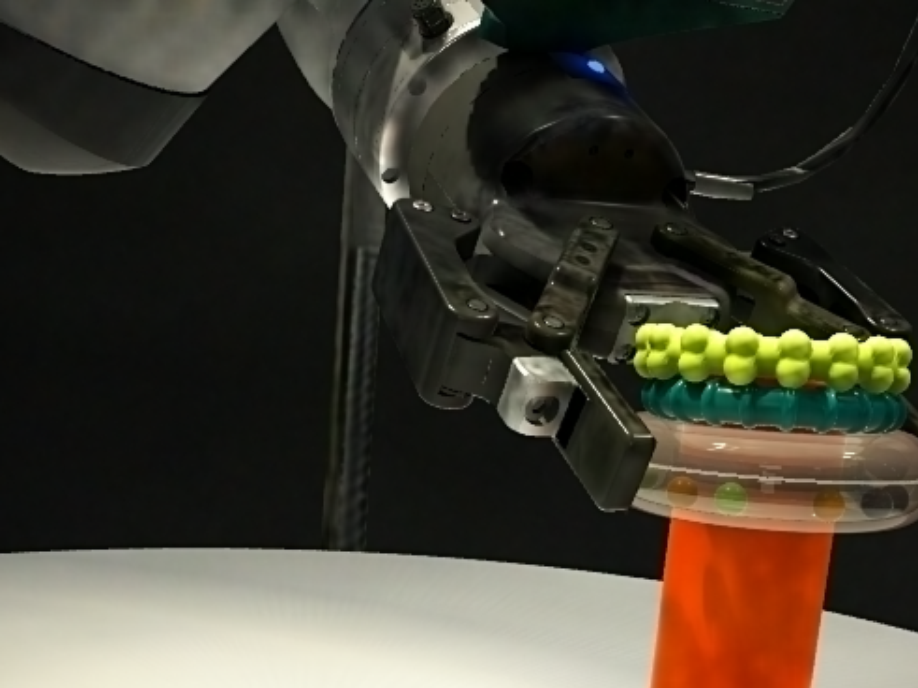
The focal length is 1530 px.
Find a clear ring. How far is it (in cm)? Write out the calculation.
Location: (866, 500)
Edges: (782, 530), (790, 432)
Size in the image = sqrt((790 - 782)^2 + (530 - 432)^2) = 98 px
Physical size ≈ 2.2 cm
Depth = focal length * physical size / size in the image = 1530 * 2.2 / 98 = 34.3 cm
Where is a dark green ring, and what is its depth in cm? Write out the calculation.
Location: (877, 414)
Edges: (641, 397), (906, 415)
Size in the image = sqrt((906 - 641)^2 + (415 - 397)^2) = 266 px
Physical size ≈ 6.4 cm
Depth = focal length * physical size / size in the image = 1530 * 6.4 / 266 = 36.8 cm
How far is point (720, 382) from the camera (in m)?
0.355
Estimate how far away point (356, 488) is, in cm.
157.9
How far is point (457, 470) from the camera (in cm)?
156.0
